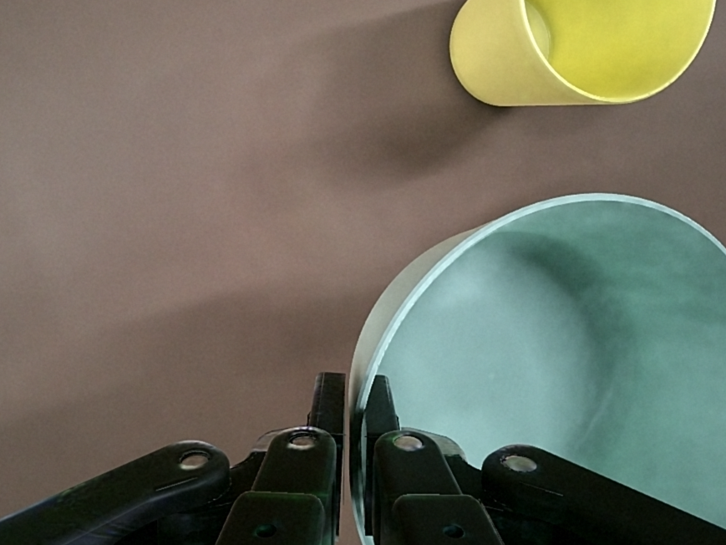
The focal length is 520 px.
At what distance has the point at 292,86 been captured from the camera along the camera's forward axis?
23.8 centimetres

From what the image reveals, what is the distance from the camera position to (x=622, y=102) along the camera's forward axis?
7.27 inches

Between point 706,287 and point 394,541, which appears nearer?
point 394,541

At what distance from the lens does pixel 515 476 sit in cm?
8.6

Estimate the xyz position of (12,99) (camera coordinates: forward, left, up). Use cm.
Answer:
(21.2, 14.9, 7.3)

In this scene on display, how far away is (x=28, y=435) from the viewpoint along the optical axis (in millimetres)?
237

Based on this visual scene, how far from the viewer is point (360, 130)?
0.25 metres

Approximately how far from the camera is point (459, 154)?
263 millimetres

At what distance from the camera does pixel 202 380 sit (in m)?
0.25

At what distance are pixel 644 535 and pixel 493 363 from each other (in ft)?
0.34

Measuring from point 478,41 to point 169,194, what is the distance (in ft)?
0.49

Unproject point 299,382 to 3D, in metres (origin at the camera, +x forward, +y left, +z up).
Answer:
(0.264, 0.032, -0.055)

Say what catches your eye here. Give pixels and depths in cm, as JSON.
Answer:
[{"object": "yellow cup", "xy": [594, 14], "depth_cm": 23.3}]

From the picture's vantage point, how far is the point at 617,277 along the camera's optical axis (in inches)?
6.63

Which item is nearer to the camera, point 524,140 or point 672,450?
point 672,450

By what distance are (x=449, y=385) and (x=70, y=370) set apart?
0.18 metres

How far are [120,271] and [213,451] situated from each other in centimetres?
17.0

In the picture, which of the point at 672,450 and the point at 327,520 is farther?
the point at 672,450
